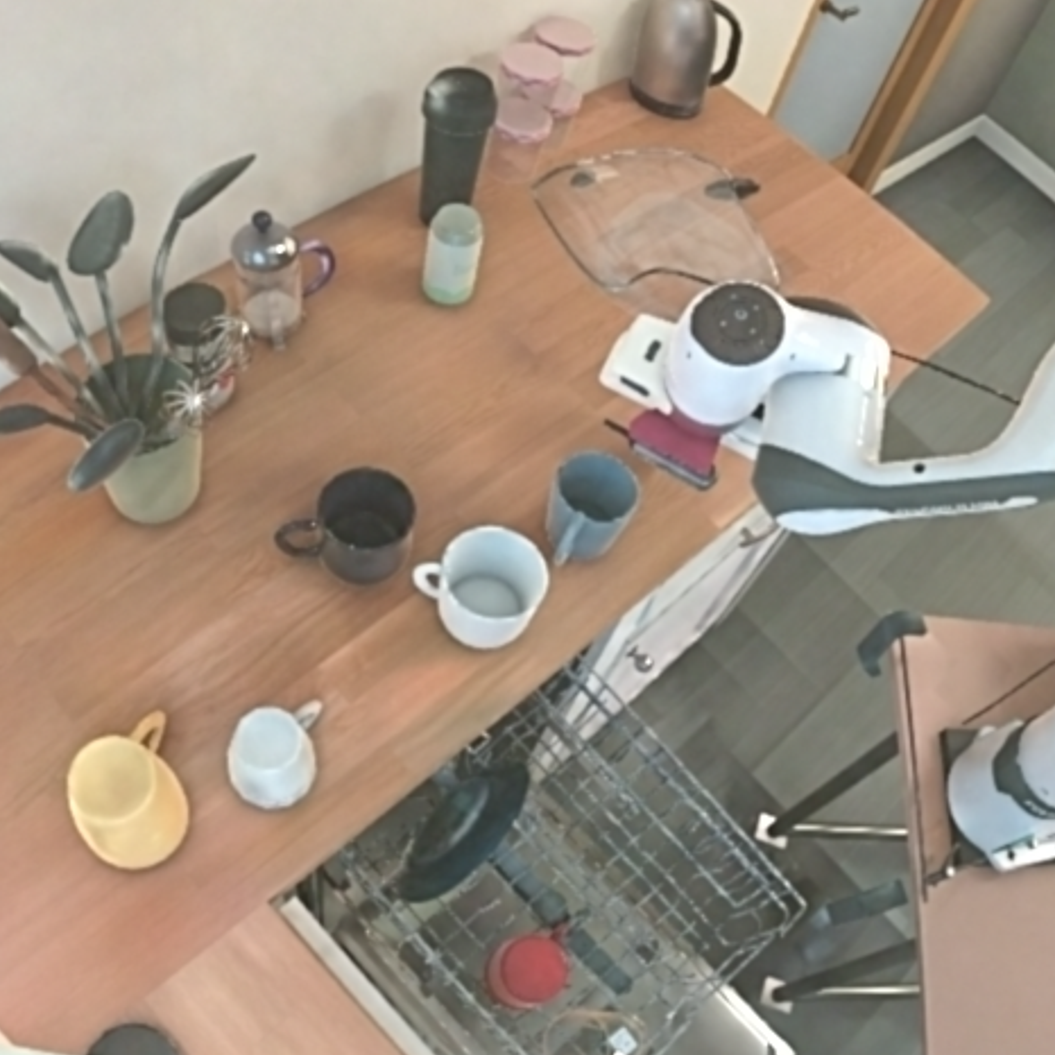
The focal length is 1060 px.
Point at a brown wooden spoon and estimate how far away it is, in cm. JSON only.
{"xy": [16, 352], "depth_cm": 85.8}
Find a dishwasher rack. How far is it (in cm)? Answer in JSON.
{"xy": [505, 868], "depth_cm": 126.8}
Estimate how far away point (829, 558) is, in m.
2.303
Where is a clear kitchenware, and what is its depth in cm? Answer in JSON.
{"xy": [691, 211], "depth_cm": 130.3}
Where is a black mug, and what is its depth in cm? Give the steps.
Pixel: (372, 530)
Edges: (328, 572), (378, 468)
Size in pixels = √((378 − 328)² + (572 − 468)²) = 115 px
Physical size ≈ 11.5 cm
Depth = focal length × physical size / size in pixels = 1060 × 11.5 / 115 = 106.0 cm
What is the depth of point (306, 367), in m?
1.189
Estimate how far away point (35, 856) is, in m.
0.908
